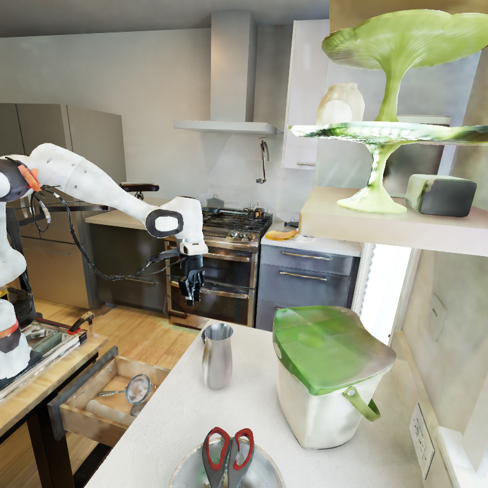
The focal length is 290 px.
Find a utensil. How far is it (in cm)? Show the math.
Pixel: (215, 482)
Edge pixels: (202, 457), (253, 457)
Apparent size = 253 - 202 = 51 px
Actual size ~ 9.2 cm
Distance = focal length * actual size / apparent size = 290 * 9.2 / 51 = 52.3 cm
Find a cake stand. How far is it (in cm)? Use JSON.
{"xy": [459, 37], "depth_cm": 35.7}
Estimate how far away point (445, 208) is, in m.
0.44
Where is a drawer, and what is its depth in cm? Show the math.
Pixel: (304, 291)
Edge pixels: (258, 281), (346, 293)
Apparent size = sqrt((346 - 258)**2 + (293 - 281)**2) = 89 px
Actual size ~ 64.5 cm
Distance = focal length * actual size / apparent size = 290 * 64.5 / 89 = 210.2 cm
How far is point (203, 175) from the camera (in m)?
2.73
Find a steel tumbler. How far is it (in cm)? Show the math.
Pixel: (218, 335)
Edge pixels: (217, 323), (217, 389)
Apparent size = 389 - 323 = 66 px
Actual size ~ 17.0 cm
Distance = focal length * actual size / apparent size = 290 * 17.0 / 66 = 74.7 cm
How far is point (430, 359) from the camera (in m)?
0.66
